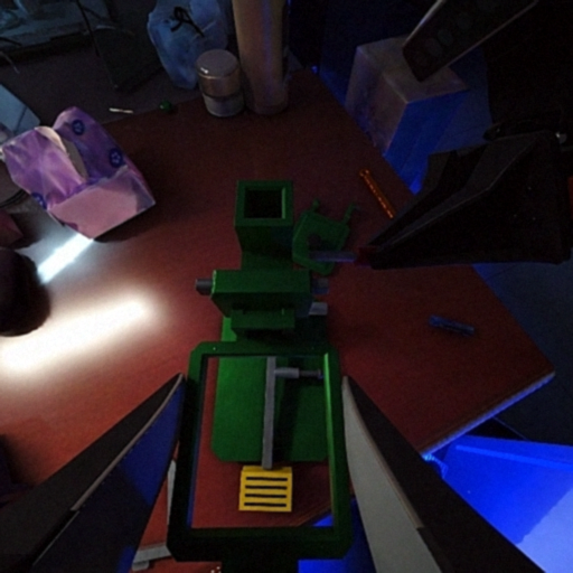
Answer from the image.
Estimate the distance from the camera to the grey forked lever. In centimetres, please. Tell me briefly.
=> 22.3 centimetres, roughly.
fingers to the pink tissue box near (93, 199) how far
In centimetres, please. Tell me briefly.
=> approx 31.1 centimetres
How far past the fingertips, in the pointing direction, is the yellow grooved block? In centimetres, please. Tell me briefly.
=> 3.5 centimetres along the approach axis.
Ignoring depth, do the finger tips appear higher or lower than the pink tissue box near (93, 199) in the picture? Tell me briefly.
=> In the picture, the finger tips appear lower than the pink tissue box near (93, 199).
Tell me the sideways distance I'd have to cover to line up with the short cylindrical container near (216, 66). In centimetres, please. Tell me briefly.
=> Maybe 8.7 centimetres to the left.
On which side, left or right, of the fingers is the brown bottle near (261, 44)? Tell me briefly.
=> Confirmed: left.
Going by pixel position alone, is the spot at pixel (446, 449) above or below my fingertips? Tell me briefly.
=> In the camera image, the spot at pixel (446, 449) is below the fingertips.
